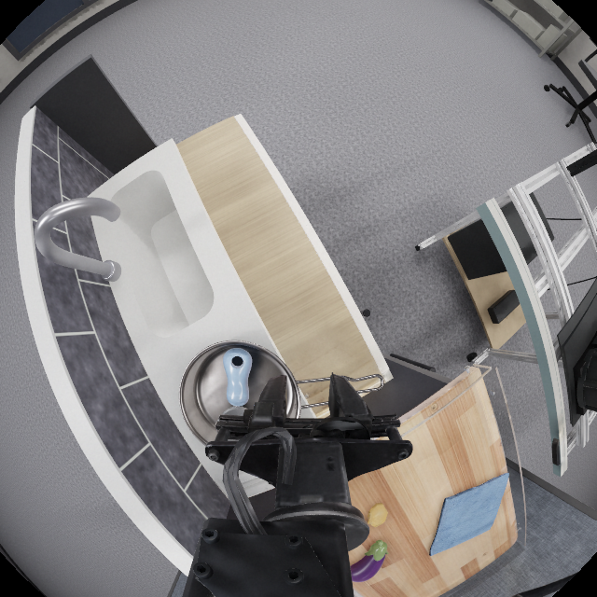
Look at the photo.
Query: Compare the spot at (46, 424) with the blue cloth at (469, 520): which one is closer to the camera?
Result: The blue cloth at (469, 520).
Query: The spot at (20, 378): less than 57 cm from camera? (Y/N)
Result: N.
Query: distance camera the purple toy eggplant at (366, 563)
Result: About 19.8 cm.
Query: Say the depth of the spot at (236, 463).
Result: About 6.6 cm.
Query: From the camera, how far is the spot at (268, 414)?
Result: About 12.6 cm.
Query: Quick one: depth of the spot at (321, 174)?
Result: About 86.1 cm.
